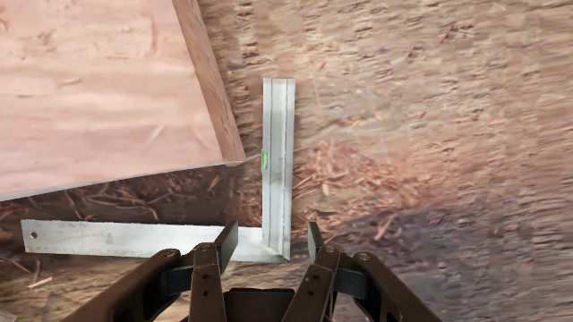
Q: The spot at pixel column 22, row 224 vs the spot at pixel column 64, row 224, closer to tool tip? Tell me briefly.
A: Nearer: the spot at pixel column 64, row 224
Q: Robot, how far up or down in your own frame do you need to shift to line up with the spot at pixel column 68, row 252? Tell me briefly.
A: 67 millimetres down in the tool frame.
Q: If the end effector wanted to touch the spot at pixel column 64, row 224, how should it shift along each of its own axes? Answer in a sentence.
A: Shift 272 millimetres left, 29 millimetres down and 66 millimetres forward.
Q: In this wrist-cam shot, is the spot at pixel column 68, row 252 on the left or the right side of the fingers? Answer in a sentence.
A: For the spot at pixel column 68, row 252, it's left.
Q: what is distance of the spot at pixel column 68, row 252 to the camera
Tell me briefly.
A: Roughly 230 millimetres.
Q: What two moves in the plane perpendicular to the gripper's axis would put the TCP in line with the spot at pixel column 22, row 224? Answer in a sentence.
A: It's 328 millimetres left and 30 millimetres down.
